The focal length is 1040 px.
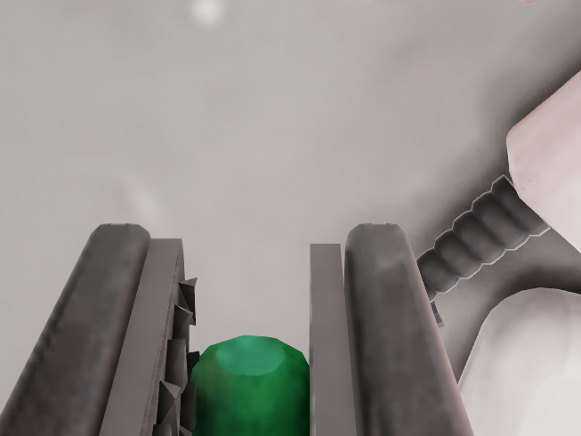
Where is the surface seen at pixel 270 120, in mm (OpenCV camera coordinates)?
(-3, -15, 158)

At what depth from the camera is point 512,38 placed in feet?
0.497

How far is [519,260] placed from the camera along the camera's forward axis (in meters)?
0.169

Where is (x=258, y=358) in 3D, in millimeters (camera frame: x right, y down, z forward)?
(-2, 9, 69)

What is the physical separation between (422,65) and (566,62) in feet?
0.070

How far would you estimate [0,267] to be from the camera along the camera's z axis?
0.169m

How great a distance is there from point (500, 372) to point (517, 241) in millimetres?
21

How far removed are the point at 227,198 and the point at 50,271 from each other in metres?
0.032

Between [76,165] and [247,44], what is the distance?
0.033 metres

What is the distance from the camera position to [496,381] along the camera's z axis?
15.9cm

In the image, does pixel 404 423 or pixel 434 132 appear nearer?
pixel 404 423

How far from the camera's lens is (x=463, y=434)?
49 millimetres

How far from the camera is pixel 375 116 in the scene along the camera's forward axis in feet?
0.516

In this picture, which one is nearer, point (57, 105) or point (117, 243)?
point (117, 243)

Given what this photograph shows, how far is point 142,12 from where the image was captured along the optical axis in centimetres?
15.0

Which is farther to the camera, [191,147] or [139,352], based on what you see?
[191,147]

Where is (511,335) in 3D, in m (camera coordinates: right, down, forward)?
(0.033, 0.018, 0.158)

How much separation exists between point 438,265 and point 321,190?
0.022 meters

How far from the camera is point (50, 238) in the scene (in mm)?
167

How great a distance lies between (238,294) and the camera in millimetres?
172
